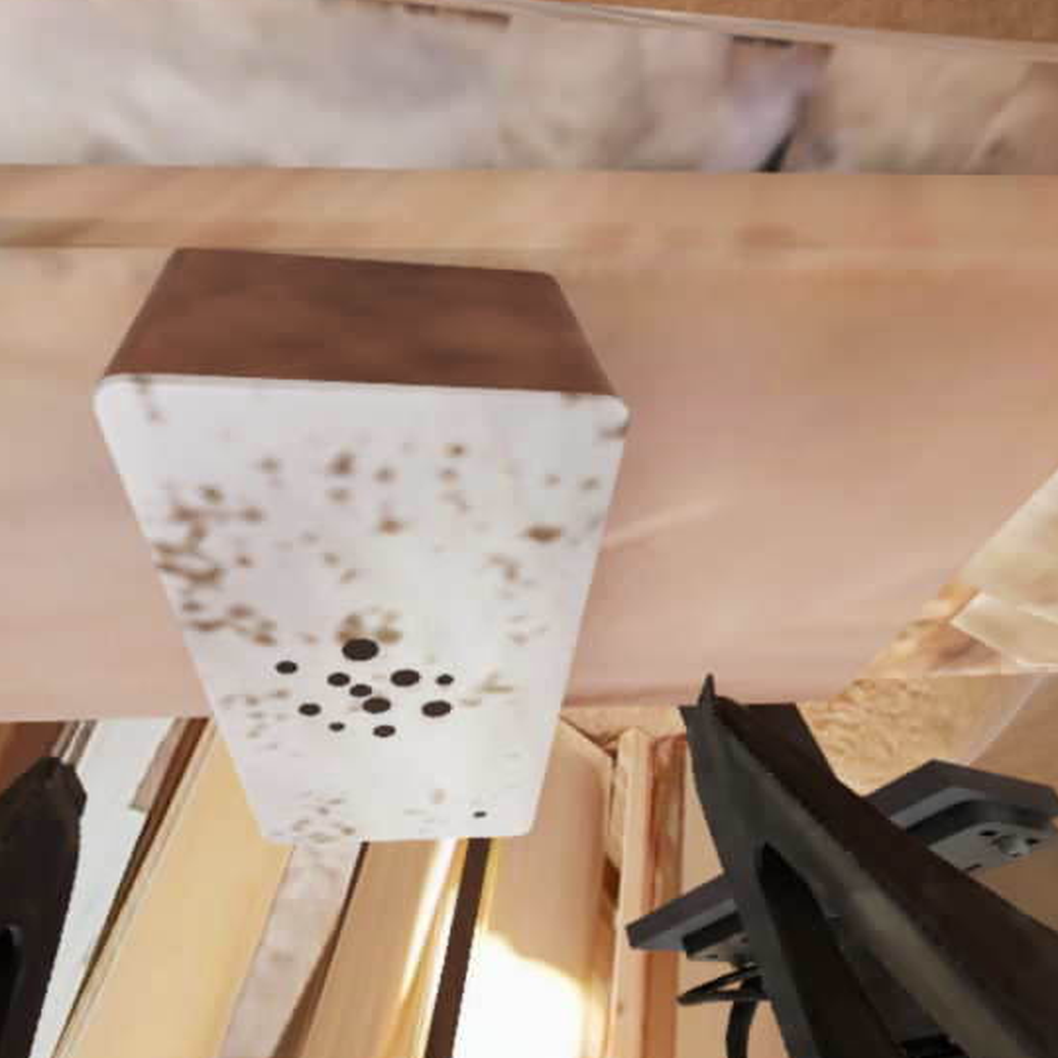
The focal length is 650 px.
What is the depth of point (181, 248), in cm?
9.5
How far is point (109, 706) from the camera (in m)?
0.169
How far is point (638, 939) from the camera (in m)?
0.400
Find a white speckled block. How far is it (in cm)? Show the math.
Location: (360, 618)
Edge pixels: (143, 538), (593, 570)
Size in the image = √((593 - 143)² + (570 - 538)²) = 451 px
Real size ≈ 6.1 cm
Distance from the camera = focal length × real size / size in the image = 650 × 6.1 / 451 = 8.8 cm
